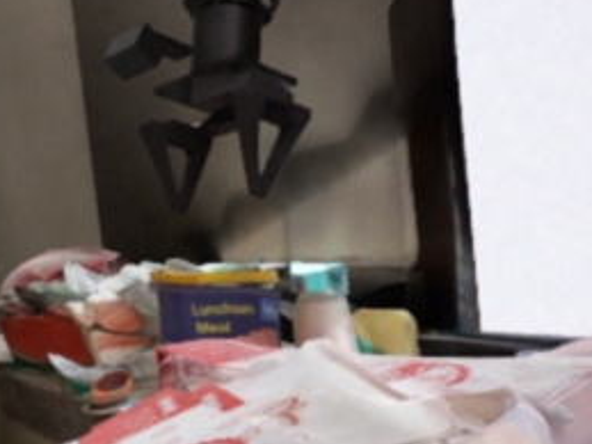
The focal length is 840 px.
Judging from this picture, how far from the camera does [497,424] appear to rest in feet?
1.16

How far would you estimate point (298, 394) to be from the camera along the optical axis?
38.1 cm

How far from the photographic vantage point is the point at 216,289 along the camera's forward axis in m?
0.69

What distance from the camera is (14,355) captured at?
0.88 metres

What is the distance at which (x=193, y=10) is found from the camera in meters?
0.70

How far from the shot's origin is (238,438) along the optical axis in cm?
33.3

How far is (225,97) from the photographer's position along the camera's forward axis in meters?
0.65

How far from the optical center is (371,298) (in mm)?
870

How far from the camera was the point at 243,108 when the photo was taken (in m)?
0.63
